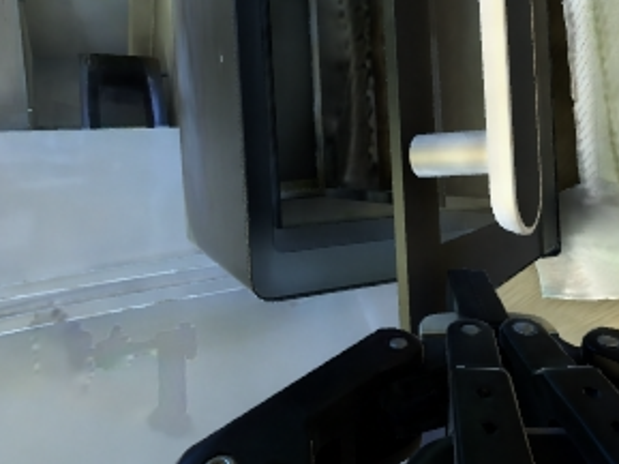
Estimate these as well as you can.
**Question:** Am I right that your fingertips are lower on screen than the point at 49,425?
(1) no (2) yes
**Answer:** 1

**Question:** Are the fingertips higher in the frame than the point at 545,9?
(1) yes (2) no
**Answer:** 2

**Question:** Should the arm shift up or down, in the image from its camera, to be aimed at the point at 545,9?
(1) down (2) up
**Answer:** 2

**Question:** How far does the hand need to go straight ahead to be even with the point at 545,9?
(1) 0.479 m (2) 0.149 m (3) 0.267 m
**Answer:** 2

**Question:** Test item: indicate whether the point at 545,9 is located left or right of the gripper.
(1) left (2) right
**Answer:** 2

